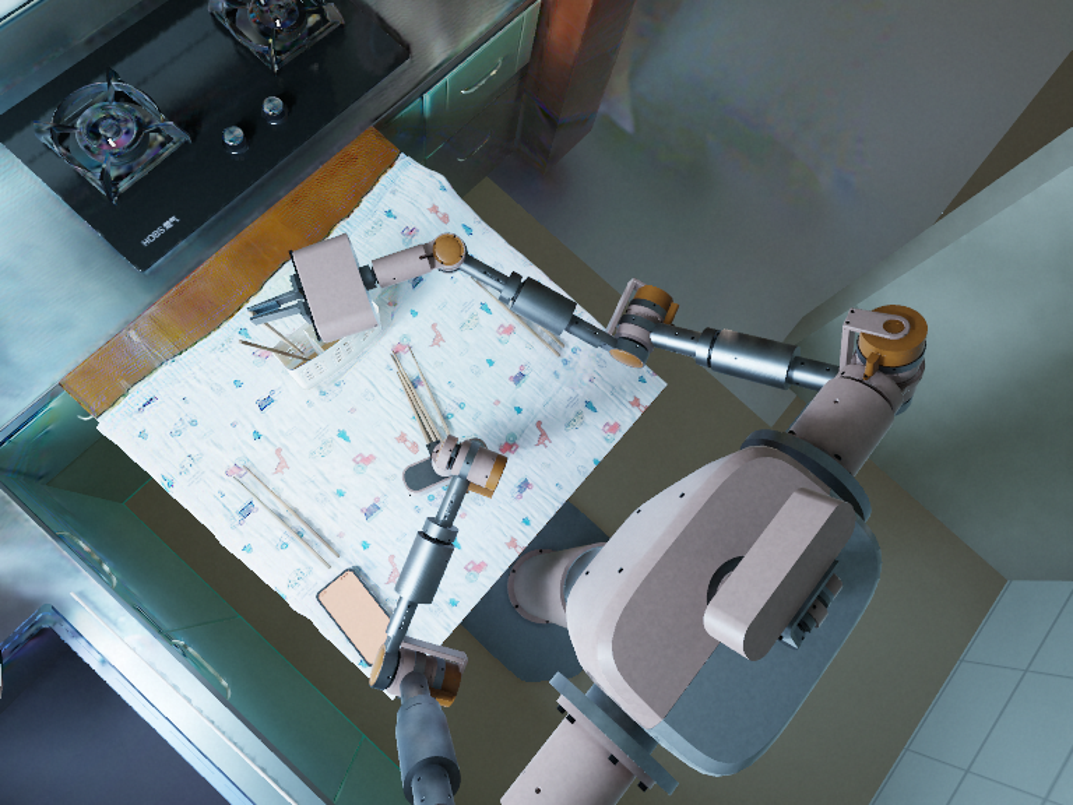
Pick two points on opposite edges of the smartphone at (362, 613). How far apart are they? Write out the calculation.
True size ≈ 8.1 cm
Edges: (341, 630), (379, 601)
Size in the image = sqrt((379 - 341)^2 + (630 - 601)^2) = 48 px
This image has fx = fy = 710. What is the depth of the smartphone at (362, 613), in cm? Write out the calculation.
Distance = focal length * true size / size in the image = 710 * 8.1 / 48 = 119.8 cm
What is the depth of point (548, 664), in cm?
203.1
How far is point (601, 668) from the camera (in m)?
0.70
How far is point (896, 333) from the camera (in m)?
0.86
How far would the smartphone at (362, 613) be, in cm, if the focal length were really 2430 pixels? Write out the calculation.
Distance = focal length * true size / size in the image = 2430 * 8.1 / 48 = 410.1 cm
